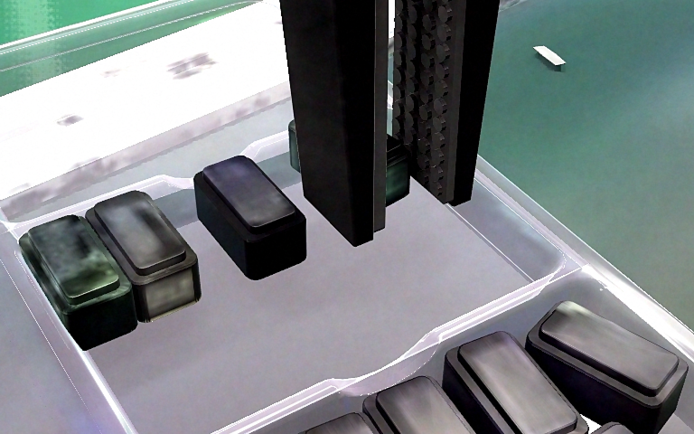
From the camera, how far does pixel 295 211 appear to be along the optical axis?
8.74 inches

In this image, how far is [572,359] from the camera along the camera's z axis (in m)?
0.193

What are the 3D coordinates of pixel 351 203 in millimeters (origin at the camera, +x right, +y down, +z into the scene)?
(1, -3, 209)

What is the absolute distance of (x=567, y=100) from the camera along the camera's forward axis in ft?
0.960

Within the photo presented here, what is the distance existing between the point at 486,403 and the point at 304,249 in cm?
5.9

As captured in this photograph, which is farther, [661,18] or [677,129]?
[661,18]

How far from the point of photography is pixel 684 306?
229mm

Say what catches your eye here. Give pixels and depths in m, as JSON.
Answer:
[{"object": "black block", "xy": [263, 218], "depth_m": 0.220}, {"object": "dark rectangular block", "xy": [80, 299], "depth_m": 0.203}]

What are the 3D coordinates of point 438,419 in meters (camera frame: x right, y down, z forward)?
(0.015, 0.034, 0.180)

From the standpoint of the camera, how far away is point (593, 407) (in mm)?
194

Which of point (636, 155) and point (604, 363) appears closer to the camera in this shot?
point (604, 363)

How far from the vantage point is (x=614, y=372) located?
0.189 m

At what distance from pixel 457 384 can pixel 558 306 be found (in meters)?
0.026

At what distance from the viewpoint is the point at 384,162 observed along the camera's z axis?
20.8cm

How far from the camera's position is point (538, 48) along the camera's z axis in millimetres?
310

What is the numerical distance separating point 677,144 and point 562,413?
11.9 cm

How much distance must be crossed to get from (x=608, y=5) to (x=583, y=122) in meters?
0.068
